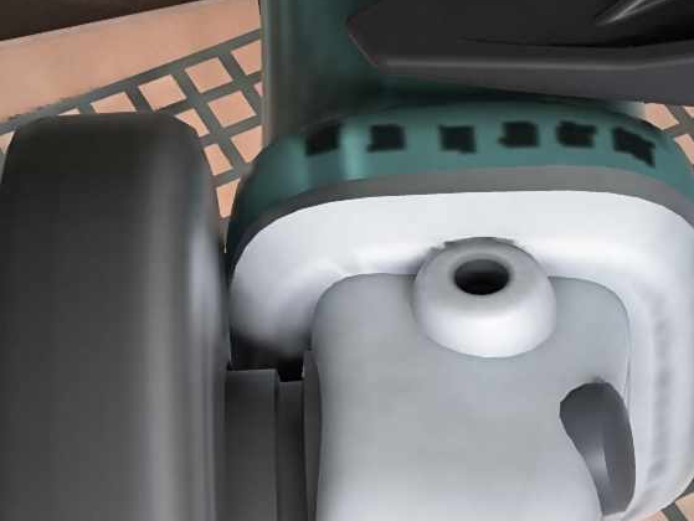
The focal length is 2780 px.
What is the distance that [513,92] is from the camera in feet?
1.302

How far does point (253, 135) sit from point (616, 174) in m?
0.345

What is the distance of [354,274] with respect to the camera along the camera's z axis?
374 millimetres

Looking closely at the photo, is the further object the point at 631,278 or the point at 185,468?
the point at 631,278

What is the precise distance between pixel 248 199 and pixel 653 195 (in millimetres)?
56

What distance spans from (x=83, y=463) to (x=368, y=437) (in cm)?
4.5

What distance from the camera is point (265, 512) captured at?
35.6cm

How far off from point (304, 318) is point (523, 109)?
0.043 m

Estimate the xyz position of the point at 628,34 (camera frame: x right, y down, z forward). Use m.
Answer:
(0.040, -0.032, 0.391)

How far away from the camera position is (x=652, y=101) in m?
0.388

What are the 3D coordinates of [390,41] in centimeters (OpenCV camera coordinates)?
(0.6, -3.1, 39.8)

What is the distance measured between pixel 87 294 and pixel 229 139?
388mm

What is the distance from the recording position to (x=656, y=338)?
1.256 feet

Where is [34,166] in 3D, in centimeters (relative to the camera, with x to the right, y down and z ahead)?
(-3.9, -1.2, 34.8)

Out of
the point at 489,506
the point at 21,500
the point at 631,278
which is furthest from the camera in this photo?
the point at 631,278

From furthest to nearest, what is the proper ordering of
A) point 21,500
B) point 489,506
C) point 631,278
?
point 631,278, point 489,506, point 21,500

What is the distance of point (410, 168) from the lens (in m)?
0.380

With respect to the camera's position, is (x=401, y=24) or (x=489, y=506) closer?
(x=489, y=506)

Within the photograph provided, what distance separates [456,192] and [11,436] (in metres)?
0.080

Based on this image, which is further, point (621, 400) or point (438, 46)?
point (438, 46)

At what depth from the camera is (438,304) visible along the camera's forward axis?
0.363 metres

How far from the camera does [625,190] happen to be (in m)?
0.376

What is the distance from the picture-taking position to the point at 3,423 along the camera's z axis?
1.061 ft
